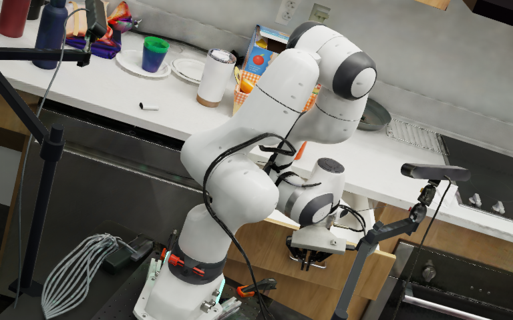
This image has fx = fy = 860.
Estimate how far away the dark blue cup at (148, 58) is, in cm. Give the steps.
Actual span ≈ 6.3 cm
Endpoints: (142, 56), (161, 62)
Apparent span = sqrt((161 - 142)^2 + (62 - 56)^2) = 20 px
Distance = focal length * actual span / apparent span = 860 * 6.3 / 20 = 270.9 cm
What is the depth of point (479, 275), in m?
2.637
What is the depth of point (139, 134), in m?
2.486
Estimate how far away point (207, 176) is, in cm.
175.1
